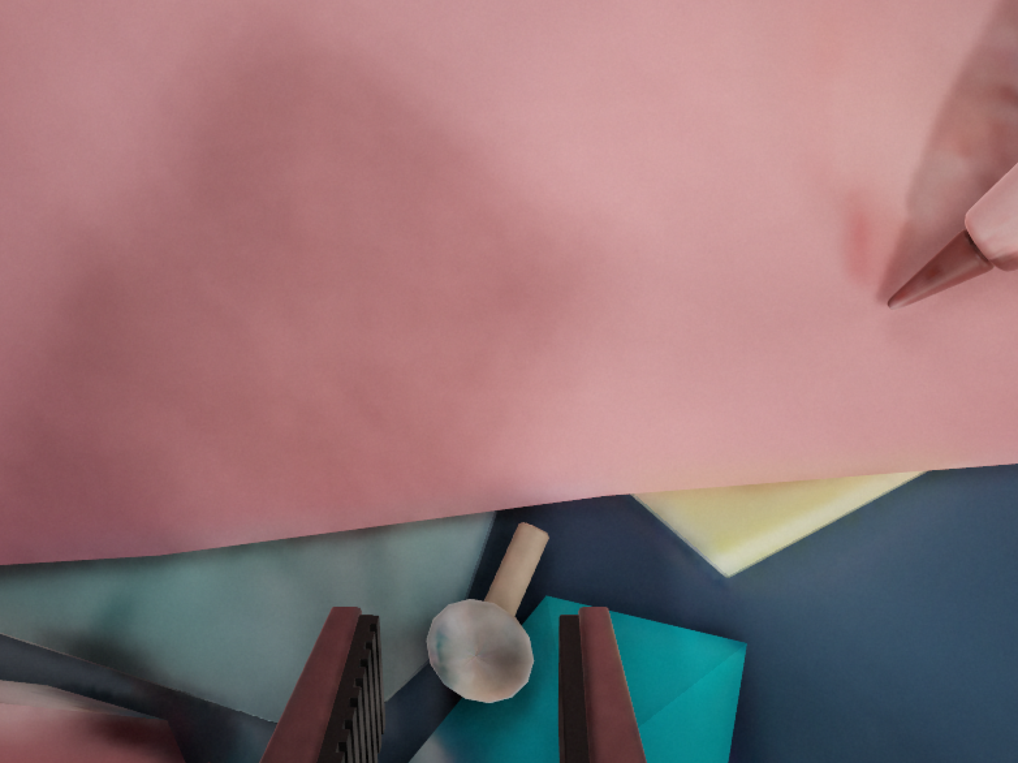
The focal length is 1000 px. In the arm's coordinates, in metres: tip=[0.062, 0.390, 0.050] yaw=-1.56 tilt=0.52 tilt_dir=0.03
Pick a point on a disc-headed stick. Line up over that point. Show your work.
Disc-headed stick: at (487, 660)
Going straight down, the gripper lands at: (473, 667)
Gap right in the picture: about 0.002 m
Gap up in the picture: about 0.001 m
Picture right, in the arm's axes = (cos(yaw), sin(yaw)) = (cos(-1.56), sin(-1.56)) = (0.011, -1.000)
Picture up, in the arm's axes = (-sin(yaw), cos(yaw)) = (1.000, 0.011)
Move = gap right * picture right + gap up * picture up = 0.002 * (0.011, -1.000) + 0.001 * (1.000, 0.011) = (0.001, -0.002) m
New position = tip + move = (0.062, 0.390) + (0.001, -0.002) = (0.063, 0.388) m
Distance to move = sqrt(0.001^2 + (-0.002)^2) = 0.002 m
Lined up to begin with (within 0.02 m)? 0.002 < 0.02, so yes
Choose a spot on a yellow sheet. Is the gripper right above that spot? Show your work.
Yellow sheet: at (754, 520)
Going straight down, the gripper lands at: (473, 667)
Gap right in the picture: about 0.048 m
Gap up in the picture: about 0.023 m
Picture right, in the arm's axes = (cos(yaw), sin(yaw)) = (cos(-1.56), sin(-1.56)) = (0.011, -1.000)
Picture up, in the arm's axes = (-sin(yaw), cos(yaw)) = (1.000, 0.011)
Move = gap right * picture right + gap up * picture up = 0.048 * (0.011, -1.000) + 0.023 * (1.000, 0.011) = (0.024, -0.048) m
New position = tip + move = (0.062, 0.390) + (0.024, -0.048) = (0.086, 0.342) m
Distance to move = sqrt(0.024^2 + (-0.048)^2) = 0.054 m
Lined up (within 0.02 m)? 0.054 >= 0.02, so no
